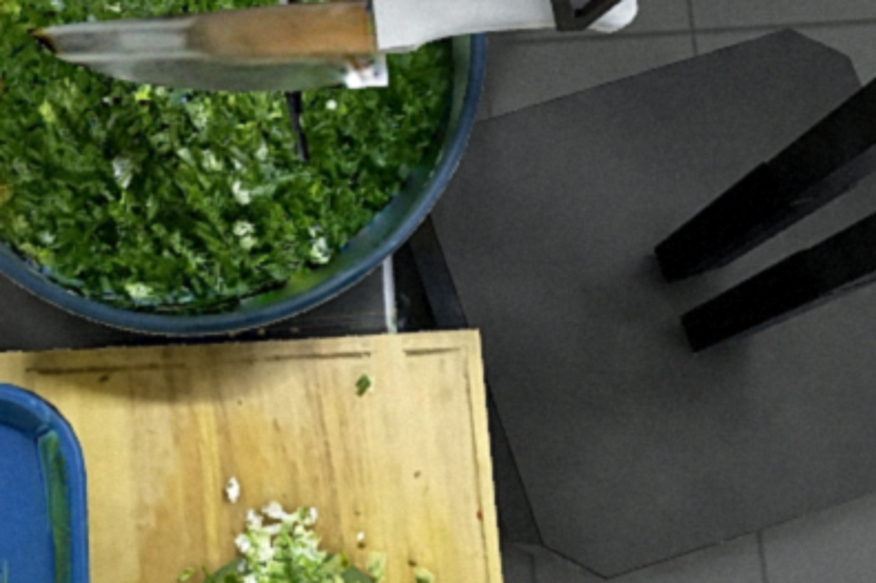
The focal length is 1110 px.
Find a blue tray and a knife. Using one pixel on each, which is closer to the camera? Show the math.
Blue tray: pixel (12, 497), depth ≈ 52.0 cm
Knife: pixel (267, 58), depth ≈ 57.8 cm
Compare the depths: 52.0 < 57.8
Closer: blue tray
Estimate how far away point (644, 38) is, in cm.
174.0
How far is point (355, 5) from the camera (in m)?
0.580
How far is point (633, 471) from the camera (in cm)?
138.3
